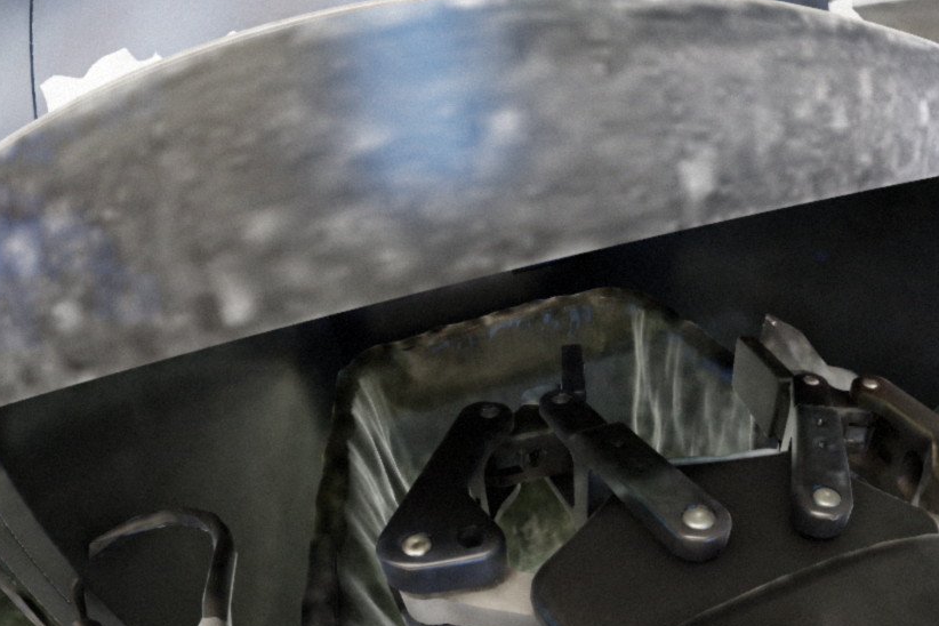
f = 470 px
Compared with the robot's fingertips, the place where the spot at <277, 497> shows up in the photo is lower.
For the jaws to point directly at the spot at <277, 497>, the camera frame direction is down.
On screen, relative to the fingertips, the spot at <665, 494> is lower.
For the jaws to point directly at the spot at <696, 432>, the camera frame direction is down.
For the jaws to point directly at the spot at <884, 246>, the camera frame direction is up.
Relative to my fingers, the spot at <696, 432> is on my right.
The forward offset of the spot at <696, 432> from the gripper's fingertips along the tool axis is 21 centimetres.
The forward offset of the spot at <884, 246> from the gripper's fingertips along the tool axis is 10 centimetres.
